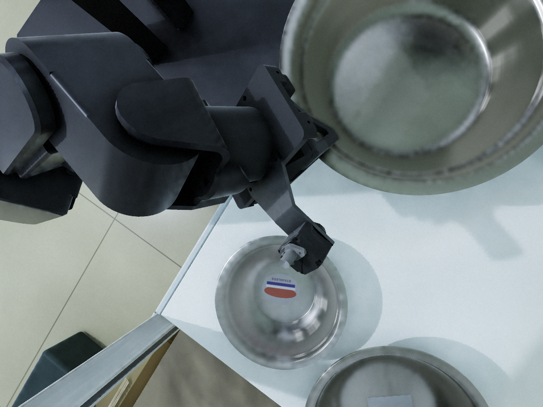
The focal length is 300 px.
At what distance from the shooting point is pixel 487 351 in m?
0.387

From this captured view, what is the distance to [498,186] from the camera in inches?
15.06

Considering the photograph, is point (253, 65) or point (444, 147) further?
point (253, 65)

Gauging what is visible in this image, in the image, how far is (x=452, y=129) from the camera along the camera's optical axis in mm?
319

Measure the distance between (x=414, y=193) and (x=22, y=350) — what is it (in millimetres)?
1352

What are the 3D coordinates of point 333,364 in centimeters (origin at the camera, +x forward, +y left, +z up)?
(36.5, -7.4, -19.4)

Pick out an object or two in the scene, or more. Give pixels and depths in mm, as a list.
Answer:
- small steel bowl [266, 326]: 428 mm

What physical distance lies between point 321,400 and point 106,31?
848mm

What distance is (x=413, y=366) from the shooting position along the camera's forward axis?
396mm

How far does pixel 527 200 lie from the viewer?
0.377m

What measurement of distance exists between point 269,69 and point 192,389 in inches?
22.36

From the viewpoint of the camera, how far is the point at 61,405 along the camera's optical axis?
276 mm

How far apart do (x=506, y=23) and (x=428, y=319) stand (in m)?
0.342

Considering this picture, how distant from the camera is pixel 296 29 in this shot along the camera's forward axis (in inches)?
11.38

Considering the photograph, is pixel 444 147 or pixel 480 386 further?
pixel 480 386

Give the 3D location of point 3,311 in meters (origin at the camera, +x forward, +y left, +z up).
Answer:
(1.052, 0.928, -0.376)

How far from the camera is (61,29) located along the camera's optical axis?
2.366 ft

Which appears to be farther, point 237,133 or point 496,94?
point 496,94
